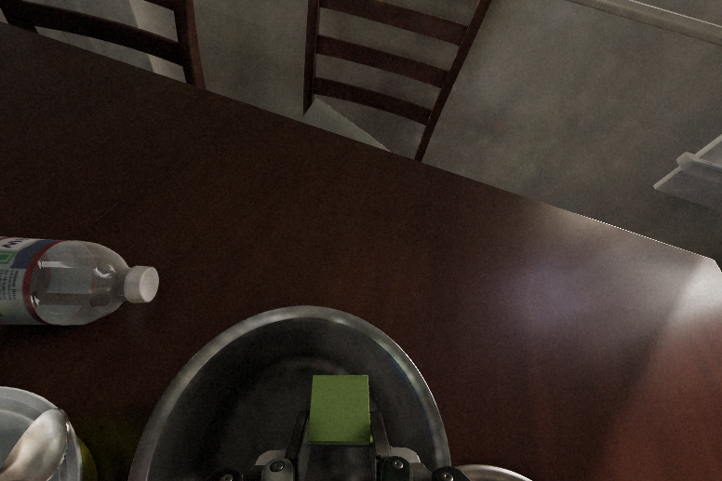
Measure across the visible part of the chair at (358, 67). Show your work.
Real size ≈ 40.3 cm
Edge pixels: (304, 64), (458, 73)
Apparent size = sqrt((458 - 304)^2 + (73 - 64)^2) = 154 px
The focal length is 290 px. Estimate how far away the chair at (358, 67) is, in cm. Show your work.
Depth = focal length * real size / apparent size = 290 * 40.3 / 154 = 75.9 cm
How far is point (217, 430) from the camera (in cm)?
20.1
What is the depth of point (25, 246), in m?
0.20
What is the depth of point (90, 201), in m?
0.30
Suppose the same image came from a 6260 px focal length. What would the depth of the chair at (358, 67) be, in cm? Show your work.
Depth = focal length * real size / apparent size = 6260 * 40.3 / 154 = 1638.2 cm
